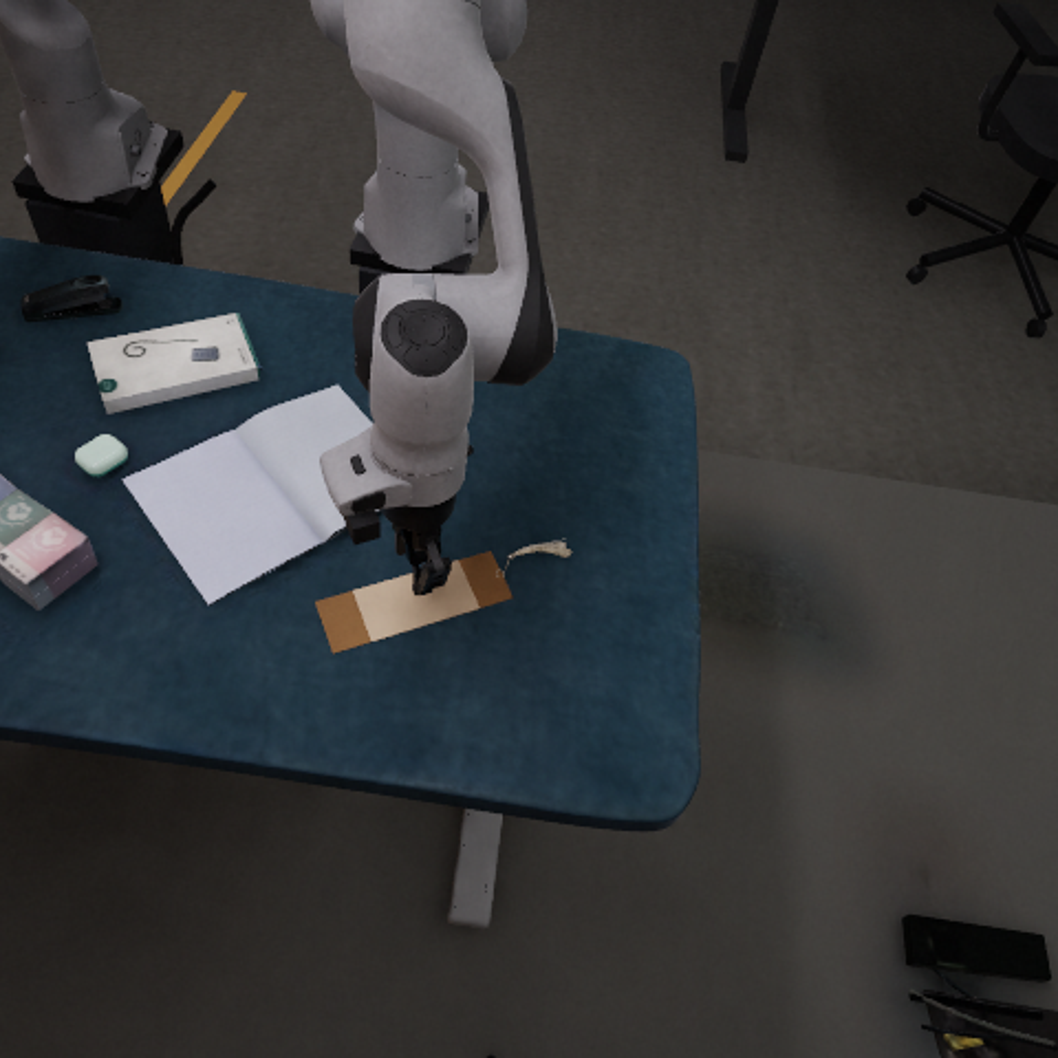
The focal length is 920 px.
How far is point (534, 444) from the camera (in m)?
1.181
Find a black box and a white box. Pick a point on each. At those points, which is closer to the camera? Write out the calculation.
Black box: at (951, 940), depth: about 157.8 cm
White box: at (157, 375), depth: about 114.3 cm
Comparison: 114.3 < 157.8
Closer to the camera: white box
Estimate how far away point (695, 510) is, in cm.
114.7
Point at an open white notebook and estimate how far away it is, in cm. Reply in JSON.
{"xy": [210, 490], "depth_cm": 107.0}
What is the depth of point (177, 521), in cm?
104.2
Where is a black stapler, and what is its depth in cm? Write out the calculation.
Position in the image: (80, 289)
Opposite edges: (20, 303), (103, 294)
Size in the image = sqrt((103 - 20)^2 + (303 - 294)^2) = 83 px
Physical size: about 10.3 cm
Depth = focal length * physical size / size in the image = 920 * 10.3 / 83 = 114.2 cm
